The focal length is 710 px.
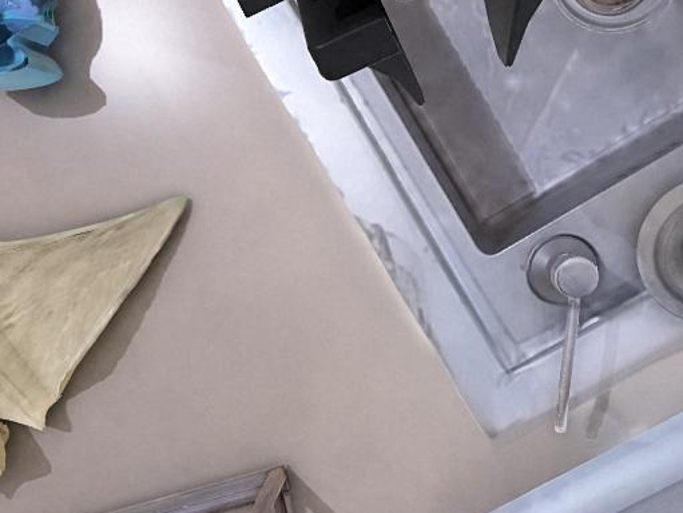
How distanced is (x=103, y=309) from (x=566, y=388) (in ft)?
0.97

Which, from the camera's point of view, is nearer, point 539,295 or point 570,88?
point 539,295

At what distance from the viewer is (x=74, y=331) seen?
483 millimetres

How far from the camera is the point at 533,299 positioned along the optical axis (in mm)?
439

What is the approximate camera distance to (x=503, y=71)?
25.24 inches

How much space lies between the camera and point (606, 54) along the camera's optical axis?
628 mm

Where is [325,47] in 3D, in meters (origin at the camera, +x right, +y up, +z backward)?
(-0.004, 0.051, -0.179)

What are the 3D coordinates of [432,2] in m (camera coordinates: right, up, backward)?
(0.082, 0.228, -0.647)

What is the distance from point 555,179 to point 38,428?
461mm

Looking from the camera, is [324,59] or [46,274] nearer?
[324,59]

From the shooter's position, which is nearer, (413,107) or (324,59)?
(324,59)

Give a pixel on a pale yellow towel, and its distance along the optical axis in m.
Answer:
(22, 309), 0.484 m

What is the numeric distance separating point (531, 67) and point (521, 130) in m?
0.06

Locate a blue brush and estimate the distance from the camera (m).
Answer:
(16, 28), 0.439 m

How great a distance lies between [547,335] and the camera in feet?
1.44

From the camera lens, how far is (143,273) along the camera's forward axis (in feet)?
1.52

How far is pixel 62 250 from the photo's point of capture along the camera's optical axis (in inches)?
18.51

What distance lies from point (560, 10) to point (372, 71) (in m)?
0.28

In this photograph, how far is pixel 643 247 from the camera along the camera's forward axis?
0.41 metres
